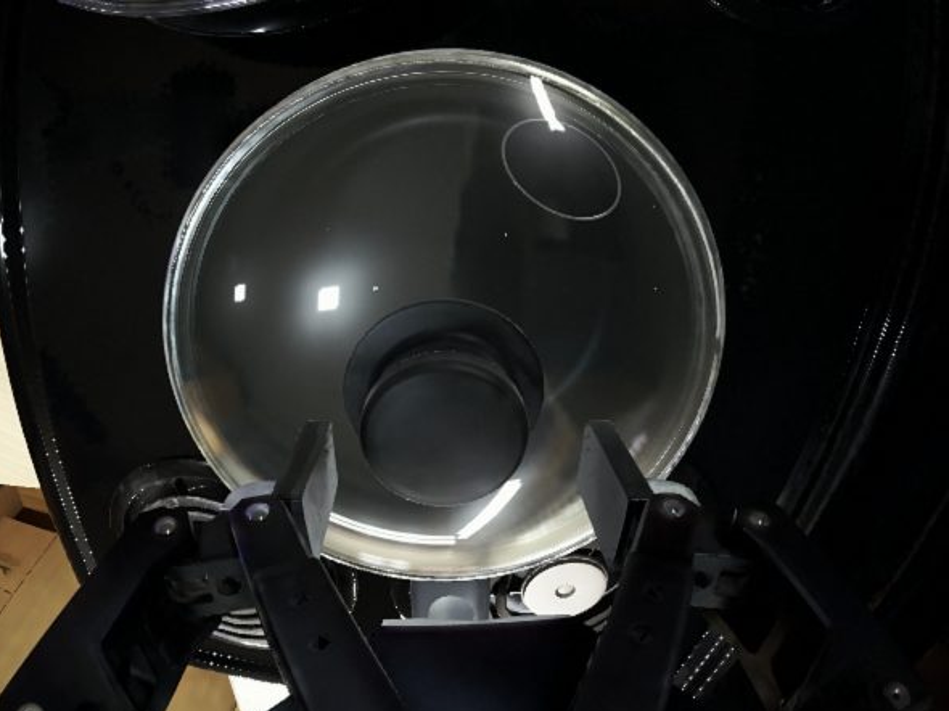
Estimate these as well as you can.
Should the jaws be shifted right to match up with point (240,24)? no
Lining up with point (288,68) — what's the left/right and up/down move for the gripper? Answer in centimeters. Use signs: + is left and up. (7.2, 12.3)
Quick sanity check: is point (755,264) closer than 27 cm to the end effector tips? yes
How far should the end effector advance along its axis to be level with point (240,24)? Answer in centimeters. 10.8
